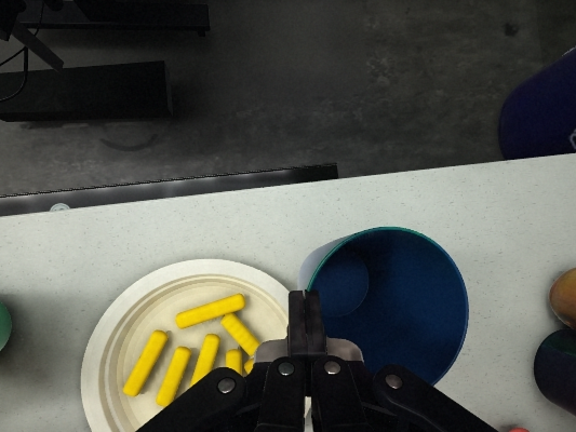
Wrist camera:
The yellow stick at x=241, y=337 sits 26.7 centimetres from the camera.
Point x=411, y=204 sits 30.3 centimetres from the camera.
Point x=503, y=23 sits 131.0 centimetres from the camera.
Point x=230, y=214 sits 27.9 centimetres from the camera.
Point x=397, y=91 sits 124.1 centimetres from the camera.
